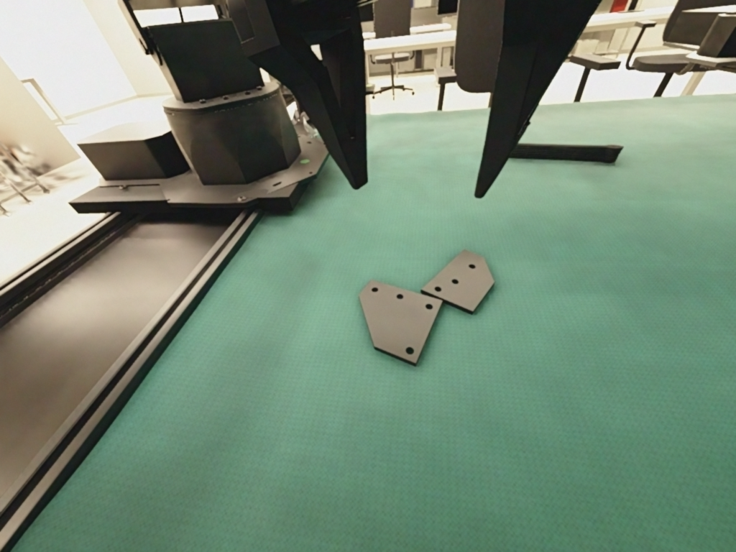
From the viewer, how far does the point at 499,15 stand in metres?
1.191

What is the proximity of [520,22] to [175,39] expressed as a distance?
0.992ft

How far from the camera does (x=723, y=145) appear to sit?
0.333m

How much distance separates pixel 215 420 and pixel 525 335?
18.7 centimetres

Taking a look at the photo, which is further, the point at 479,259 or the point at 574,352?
the point at 479,259

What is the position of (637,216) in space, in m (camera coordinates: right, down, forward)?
(0.247, -0.054, 0.246)

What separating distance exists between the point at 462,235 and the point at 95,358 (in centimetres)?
30.0

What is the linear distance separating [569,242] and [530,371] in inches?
5.42

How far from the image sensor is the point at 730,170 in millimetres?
289

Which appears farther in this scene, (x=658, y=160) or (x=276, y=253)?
(x=658, y=160)

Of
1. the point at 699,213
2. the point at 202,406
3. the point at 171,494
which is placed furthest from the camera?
the point at 699,213

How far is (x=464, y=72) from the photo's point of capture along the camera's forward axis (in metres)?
1.319

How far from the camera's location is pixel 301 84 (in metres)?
0.129

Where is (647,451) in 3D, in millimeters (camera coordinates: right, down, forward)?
(127, 79, 122)

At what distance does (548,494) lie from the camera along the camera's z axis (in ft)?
0.375

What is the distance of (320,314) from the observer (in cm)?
19.5

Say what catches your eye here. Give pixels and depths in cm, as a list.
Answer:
- plate [407,333]: 17.3 cm

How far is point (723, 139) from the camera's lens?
34.4 cm
